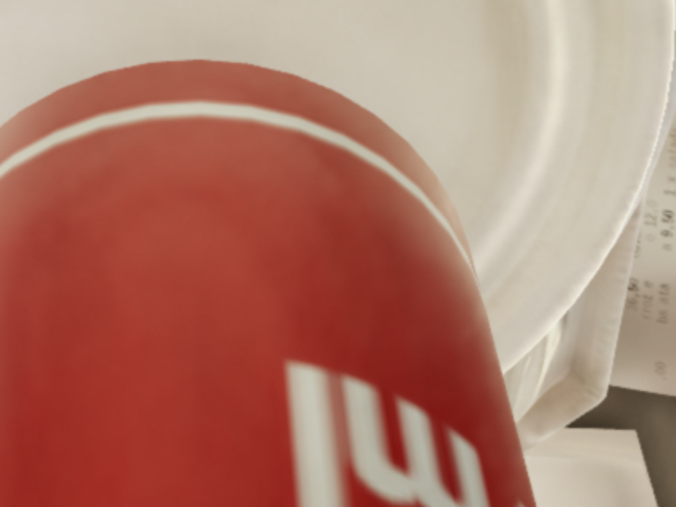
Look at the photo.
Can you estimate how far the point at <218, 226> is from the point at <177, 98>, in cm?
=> I'd say 3 centimetres.
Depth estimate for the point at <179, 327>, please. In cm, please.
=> I'd estimate 16 centimetres.
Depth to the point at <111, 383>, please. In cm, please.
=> Roughly 15 centimetres from the viewpoint.
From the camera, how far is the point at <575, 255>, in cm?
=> Approximately 26 centimetres.
